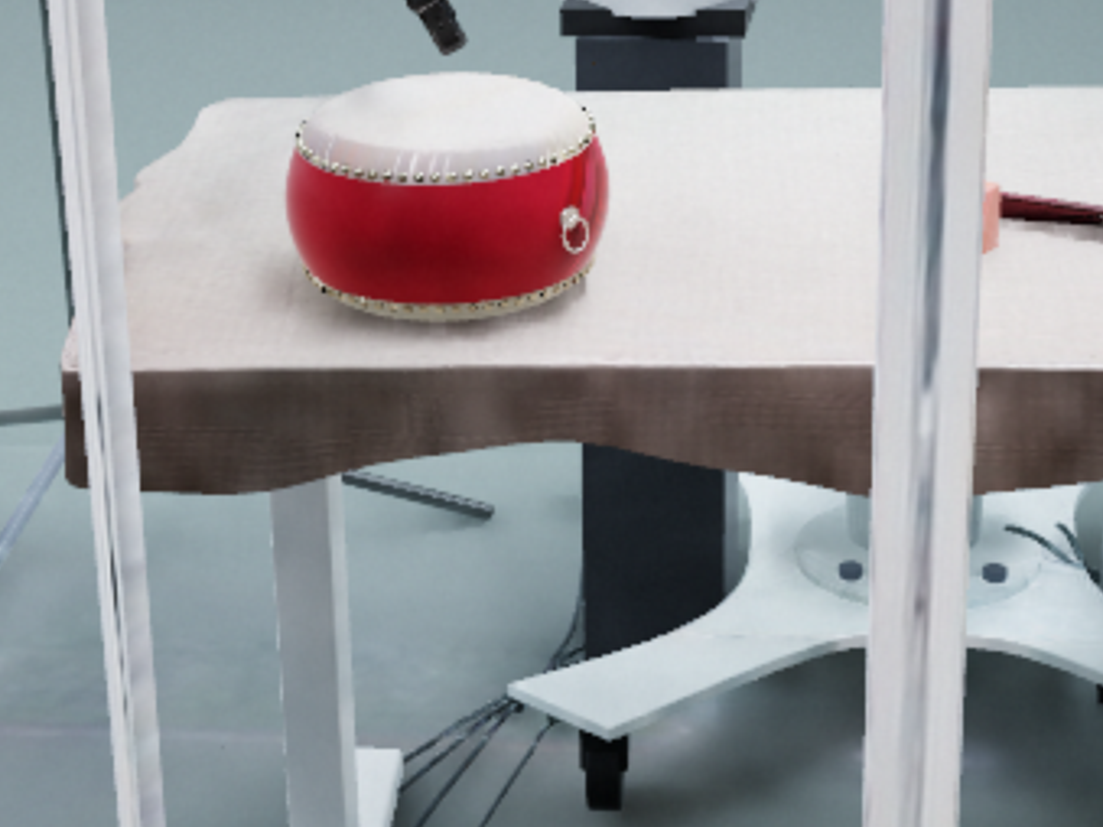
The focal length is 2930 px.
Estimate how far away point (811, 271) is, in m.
2.144
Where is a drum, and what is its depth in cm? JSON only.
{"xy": [460, 242], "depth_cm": 205.2}
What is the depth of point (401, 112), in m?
2.138
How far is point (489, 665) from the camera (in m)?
3.023
